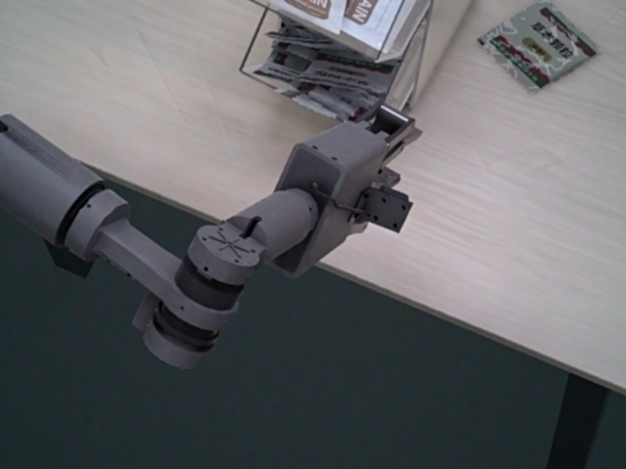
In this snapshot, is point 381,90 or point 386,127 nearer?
point 386,127

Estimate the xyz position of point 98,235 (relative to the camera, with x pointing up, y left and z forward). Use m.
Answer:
(-0.001, 0.147, 1.601)

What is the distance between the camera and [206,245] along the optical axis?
156.8 cm

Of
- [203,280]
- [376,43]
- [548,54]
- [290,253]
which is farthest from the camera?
[548,54]

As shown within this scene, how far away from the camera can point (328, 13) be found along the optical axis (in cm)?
186.7

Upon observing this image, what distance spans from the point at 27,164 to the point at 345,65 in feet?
1.460

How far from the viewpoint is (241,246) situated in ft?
5.216

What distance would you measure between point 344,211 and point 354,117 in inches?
8.84

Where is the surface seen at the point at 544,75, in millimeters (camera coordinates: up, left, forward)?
(137, -200, 2029)

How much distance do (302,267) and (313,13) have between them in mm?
258

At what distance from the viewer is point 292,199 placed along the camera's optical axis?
5.458ft

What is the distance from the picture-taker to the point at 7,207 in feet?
5.330

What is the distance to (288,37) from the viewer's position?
197.3 centimetres

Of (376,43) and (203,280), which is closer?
(203,280)

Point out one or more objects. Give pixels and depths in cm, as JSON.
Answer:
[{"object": "white sachet", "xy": [289, 93], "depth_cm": 194.9}, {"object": "container", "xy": [411, 16], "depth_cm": 186.6}, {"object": "white storage rack", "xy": [450, 15], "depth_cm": 199.1}]

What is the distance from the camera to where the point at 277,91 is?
1.942 meters

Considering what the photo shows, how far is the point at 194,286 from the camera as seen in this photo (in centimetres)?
157.5

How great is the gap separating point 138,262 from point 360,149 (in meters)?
0.213
